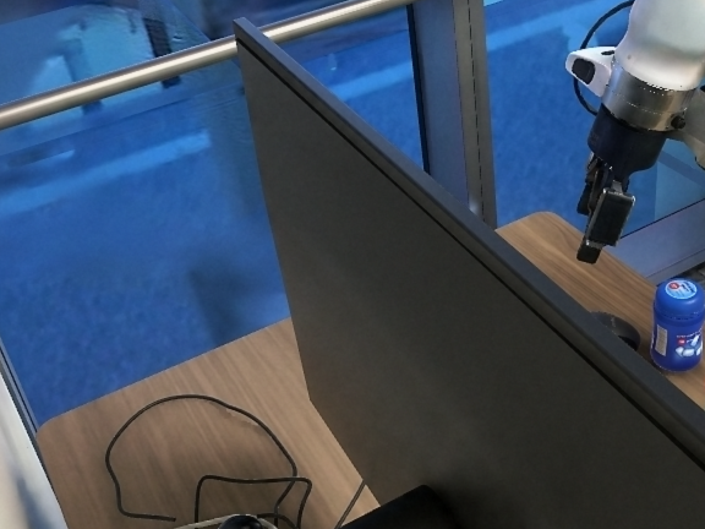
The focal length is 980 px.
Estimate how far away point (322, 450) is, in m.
1.070
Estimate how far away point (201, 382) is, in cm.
117.8
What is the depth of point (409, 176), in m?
0.546
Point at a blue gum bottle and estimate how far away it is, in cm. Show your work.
Location: (676, 336)
Opposite edges: (652, 335), (702, 338)
Size in pixels = √((702 − 652)² + (338 − 335)²) = 50 px
Real size ≈ 5.5 cm
Distance = focal length × real size ÷ size in pixels = 980 × 5.5 ÷ 50 = 107.8 cm
